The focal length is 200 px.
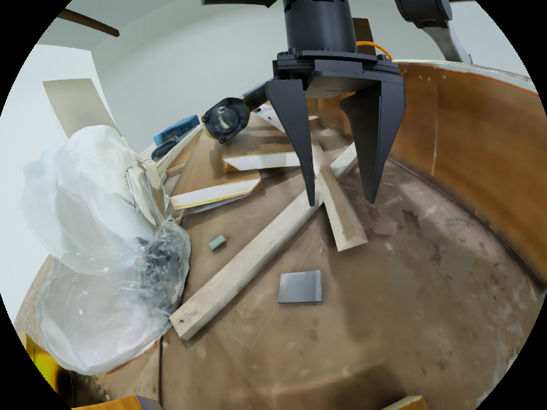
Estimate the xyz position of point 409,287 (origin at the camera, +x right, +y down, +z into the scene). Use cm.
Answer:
(8.3, 5.0, 9.3)

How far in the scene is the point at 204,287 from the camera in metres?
0.126

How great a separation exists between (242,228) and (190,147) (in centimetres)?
39.4

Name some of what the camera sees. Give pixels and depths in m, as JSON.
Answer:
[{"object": "wide brown board", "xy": [201, 170], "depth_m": 0.263}, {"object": "white plastic bag", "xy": [121, 193], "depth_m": 0.130}, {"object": "pale wood strip", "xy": [342, 223], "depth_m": 0.132}, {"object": "small grey block", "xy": [308, 283], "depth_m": 0.117}]

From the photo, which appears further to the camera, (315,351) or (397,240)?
(397,240)

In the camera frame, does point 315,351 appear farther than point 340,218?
No

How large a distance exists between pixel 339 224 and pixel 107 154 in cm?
18.7

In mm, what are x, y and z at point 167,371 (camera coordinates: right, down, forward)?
(-68, 108, 83)

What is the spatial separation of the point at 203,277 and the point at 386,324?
0.442ft

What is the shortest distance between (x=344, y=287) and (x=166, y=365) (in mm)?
129

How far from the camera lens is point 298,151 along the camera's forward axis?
11.0 cm

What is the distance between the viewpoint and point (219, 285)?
0.125 metres

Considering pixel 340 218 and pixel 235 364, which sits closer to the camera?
pixel 235 364

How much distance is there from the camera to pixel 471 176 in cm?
10.1

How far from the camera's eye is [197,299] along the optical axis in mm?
119

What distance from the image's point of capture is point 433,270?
0.095m

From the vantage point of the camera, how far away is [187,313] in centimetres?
11.1

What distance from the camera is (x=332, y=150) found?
0.272 metres
